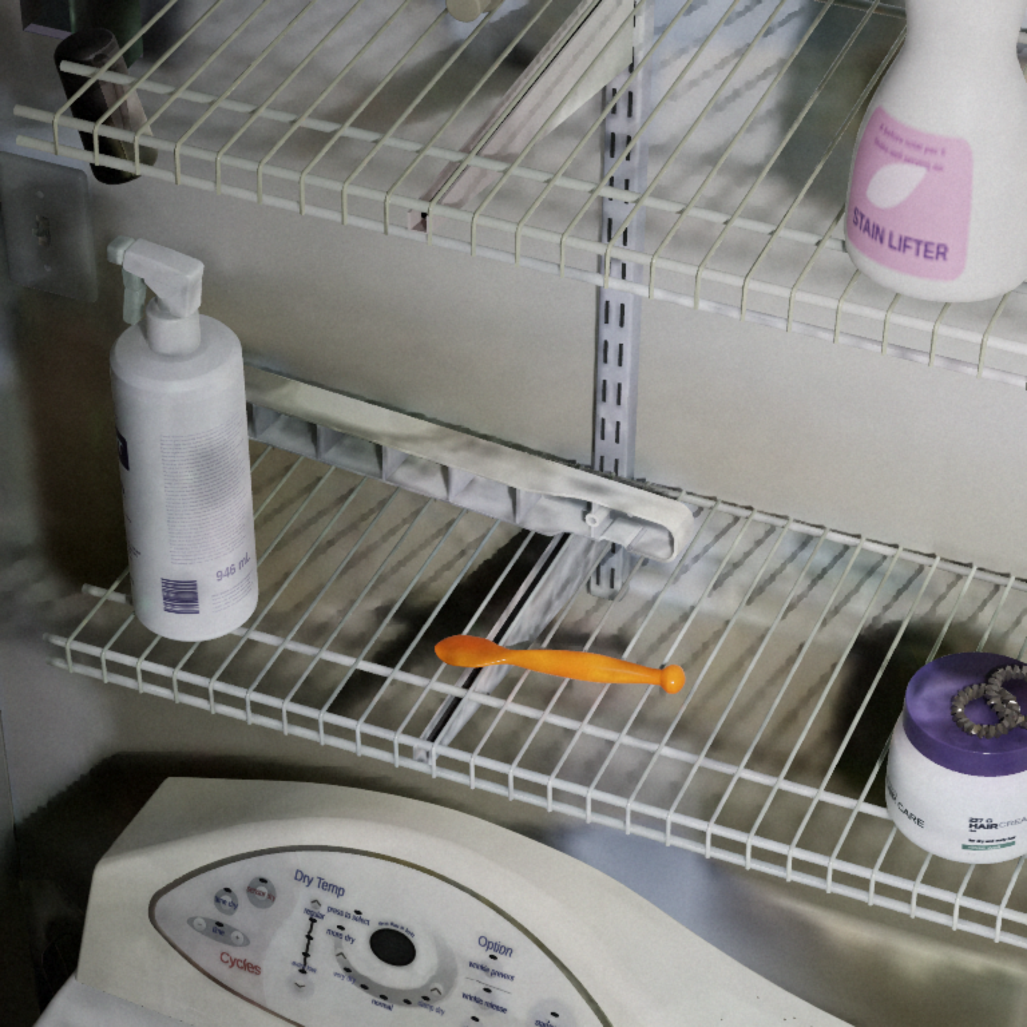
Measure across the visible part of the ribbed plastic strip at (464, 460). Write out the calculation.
Actual size: about 4.8 cm
Edges: (451, 503), (472, 436)
Size in pixels = sqrt((472 - 451)^2 + (503 - 436)^2) = 70 px
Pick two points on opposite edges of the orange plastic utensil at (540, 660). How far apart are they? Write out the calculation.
Actual size: about 16.0 cm
Edges: (434, 647), (685, 679)
Size in pixels = sqrt((685 - 434)^2 + (679 - 647)^2) = 253 px
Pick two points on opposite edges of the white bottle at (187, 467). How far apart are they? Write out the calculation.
Actual size: about 7.9 cm
Edges: (120, 472), (249, 463)
Size in pixels = sqrt((249 - 120)^2 + (472 - 463)^2) = 129 px
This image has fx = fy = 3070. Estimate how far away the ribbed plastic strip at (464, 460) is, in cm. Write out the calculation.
Depth = focal length * actual size / size in pixels = 3070 * 4.8 / 70 = 210.5 cm
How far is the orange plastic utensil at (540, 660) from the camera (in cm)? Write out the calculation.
Depth = focal length * actual size / size in pixels = 3070 * 16.0 / 253 = 194.2 cm
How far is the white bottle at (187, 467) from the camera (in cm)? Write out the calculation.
Depth = focal length * actual size / size in pixels = 3070 * 7.9 / 129 = 188.0 cm
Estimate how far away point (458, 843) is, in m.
2.009
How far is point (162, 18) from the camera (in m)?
2.033
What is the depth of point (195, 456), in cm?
183.8
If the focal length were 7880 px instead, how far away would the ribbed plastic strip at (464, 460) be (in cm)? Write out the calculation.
Depth = focal length * actual size / size in pixels = 7880 * 4.8 / 70 = 540.3 cm
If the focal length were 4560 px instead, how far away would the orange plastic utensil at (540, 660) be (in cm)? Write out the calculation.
Depth = focal length * actual size / size in pixels = 4560 * 16.0 / 253 = 288.4 cm
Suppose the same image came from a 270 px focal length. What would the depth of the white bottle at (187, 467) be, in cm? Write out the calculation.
Depth = focal length * actual size / size in pixels = 270 * 7.9 / 129 = 16.5 cm
